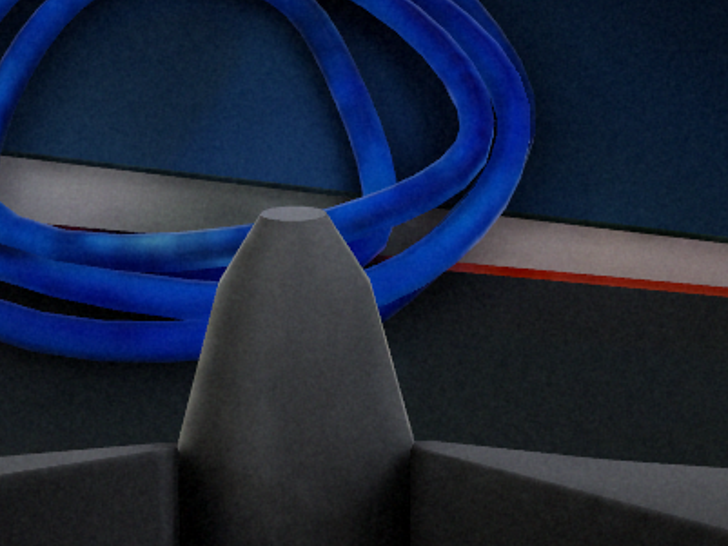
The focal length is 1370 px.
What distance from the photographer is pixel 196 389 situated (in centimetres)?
8.1

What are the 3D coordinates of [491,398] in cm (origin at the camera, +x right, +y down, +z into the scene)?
(2.4, 2.4, 26.4)

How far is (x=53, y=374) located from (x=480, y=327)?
0.084 metres

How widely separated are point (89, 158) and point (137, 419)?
0.071 m

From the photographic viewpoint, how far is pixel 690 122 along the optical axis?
1.021ft

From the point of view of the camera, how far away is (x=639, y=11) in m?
0.336

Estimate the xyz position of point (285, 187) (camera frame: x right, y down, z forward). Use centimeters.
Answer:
(-1.7, -1.9, 30.0)

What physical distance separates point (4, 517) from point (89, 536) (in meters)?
0.012

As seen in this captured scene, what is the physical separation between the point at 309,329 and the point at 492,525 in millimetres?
30

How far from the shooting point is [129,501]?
0.066 m

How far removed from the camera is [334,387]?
0.078 meters

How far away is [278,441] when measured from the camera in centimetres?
7.7

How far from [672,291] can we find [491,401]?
0.047 metres

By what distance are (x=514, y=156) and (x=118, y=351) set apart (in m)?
0.092

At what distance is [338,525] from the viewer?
0.078m

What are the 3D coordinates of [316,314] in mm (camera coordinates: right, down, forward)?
(-3, 2, 77)

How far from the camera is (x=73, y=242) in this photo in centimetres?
27.1

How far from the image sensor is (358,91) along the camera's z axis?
30.7cm
